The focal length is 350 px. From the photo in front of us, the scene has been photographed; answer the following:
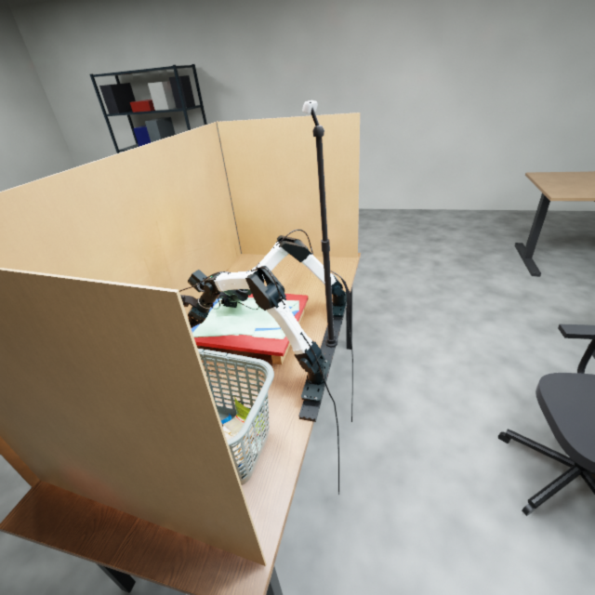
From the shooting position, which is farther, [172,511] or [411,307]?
[411,307]

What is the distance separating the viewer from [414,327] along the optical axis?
2.687 metres

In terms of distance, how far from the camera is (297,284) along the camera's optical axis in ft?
6.384

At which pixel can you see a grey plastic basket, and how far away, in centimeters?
[222, 412], 122.2 centimeters

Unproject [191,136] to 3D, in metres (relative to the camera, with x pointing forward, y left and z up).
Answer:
(1.693, 0.516, 0.789)

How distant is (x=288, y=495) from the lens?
98.3cm

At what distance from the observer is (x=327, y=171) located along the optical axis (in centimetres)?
189.9

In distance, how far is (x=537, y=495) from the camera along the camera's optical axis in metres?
1.531

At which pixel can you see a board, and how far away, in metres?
[236, 341], 1.432 metres

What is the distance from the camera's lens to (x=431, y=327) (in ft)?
8.760

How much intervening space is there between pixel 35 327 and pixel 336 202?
1670mm

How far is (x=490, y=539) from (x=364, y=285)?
211.2cm

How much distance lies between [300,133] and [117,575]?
2.132 metres

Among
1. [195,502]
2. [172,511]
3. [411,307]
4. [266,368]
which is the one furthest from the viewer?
[411,307]

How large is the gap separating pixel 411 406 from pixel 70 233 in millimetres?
1920

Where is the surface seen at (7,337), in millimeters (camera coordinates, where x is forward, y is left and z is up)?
(612, 512, -70)

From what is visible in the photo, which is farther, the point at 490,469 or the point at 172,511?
the point at 490,469

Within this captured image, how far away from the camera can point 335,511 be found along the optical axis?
1628 mm

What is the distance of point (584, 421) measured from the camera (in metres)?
1.395
